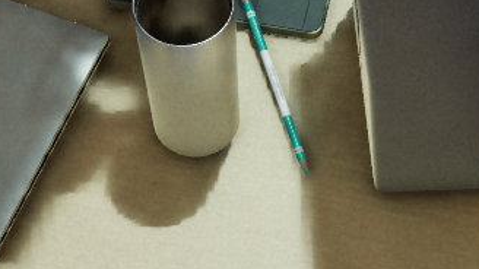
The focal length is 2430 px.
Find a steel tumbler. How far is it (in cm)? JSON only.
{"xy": [171, 25], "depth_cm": 198.8}
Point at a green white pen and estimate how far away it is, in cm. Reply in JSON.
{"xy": [284, 104], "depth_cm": 206.5}
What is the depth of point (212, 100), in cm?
197.0
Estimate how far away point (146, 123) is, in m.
2.061
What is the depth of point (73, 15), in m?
2.109
